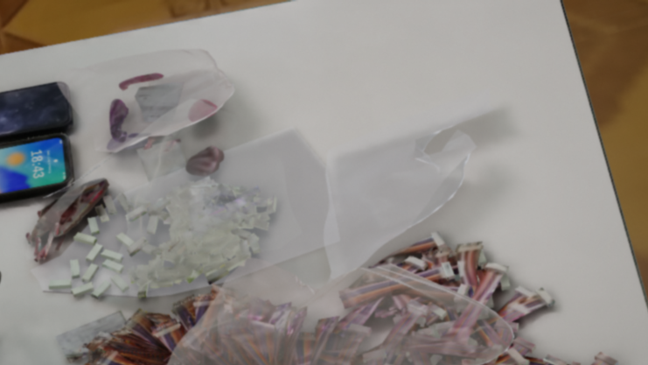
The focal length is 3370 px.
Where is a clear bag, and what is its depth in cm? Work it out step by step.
Pixel: (374, 332)
Endpoints: (175, 347), (502, 319)
Span in the image = √((502 − 175)² + (347 − 319)²) = 328 px
Physical span ≈ 31.3 cm
Distance = focal length × physical span ÷ span in the image = 3370 × 31.3 ÷ 328 = 321.6 cm
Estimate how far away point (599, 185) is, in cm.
328.5
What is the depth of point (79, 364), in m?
3.221
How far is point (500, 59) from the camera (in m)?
3.421
